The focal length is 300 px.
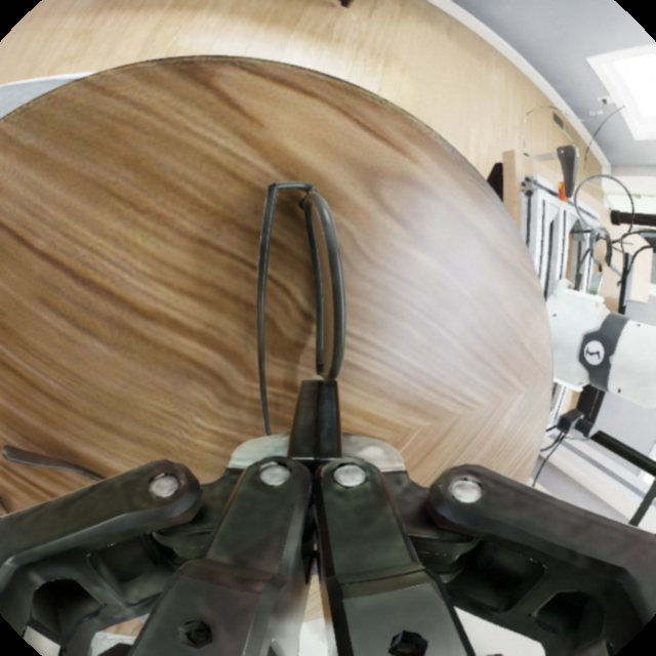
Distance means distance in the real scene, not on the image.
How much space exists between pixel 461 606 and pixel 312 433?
4.9 cm

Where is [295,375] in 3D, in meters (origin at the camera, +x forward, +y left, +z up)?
(0.116, 0.013, -0.019)

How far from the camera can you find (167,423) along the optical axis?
10.2 centimetres

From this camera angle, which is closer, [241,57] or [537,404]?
[241,57]

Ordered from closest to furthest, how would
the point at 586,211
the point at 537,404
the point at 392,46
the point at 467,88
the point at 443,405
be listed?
the point at 443,405
the point at 537,404
the point at 586,211
the point at 392,46
the point at 467,88

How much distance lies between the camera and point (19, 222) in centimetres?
6.3

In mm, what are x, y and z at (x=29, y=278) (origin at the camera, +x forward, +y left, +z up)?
(70, 110, 18)

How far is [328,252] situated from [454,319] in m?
0.091

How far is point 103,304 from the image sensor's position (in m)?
0.084

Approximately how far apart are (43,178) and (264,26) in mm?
1331

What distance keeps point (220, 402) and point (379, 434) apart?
77 mm

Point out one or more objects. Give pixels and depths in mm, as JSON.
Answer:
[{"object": "sunglasses", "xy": [325, 281], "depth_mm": 100}]

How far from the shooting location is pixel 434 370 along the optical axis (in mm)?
140

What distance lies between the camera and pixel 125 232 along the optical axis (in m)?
0.081

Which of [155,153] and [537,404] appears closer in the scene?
[155,153]

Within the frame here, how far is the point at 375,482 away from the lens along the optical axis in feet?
0.140

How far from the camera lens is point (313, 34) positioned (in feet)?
2.623

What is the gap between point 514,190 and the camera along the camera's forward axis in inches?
15.31
